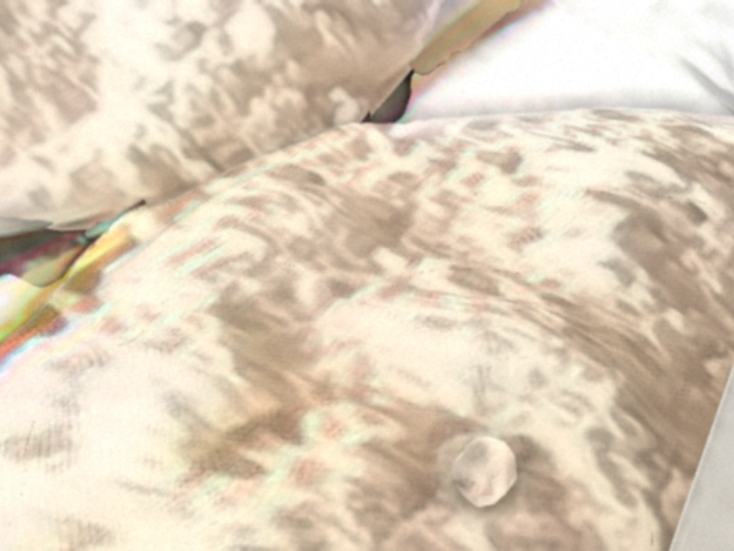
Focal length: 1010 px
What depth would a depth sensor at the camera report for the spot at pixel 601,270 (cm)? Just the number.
36.0
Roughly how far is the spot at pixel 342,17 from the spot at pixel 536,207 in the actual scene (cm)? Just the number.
18.8
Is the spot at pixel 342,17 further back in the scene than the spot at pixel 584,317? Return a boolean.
true
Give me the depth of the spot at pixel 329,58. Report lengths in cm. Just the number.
52.9
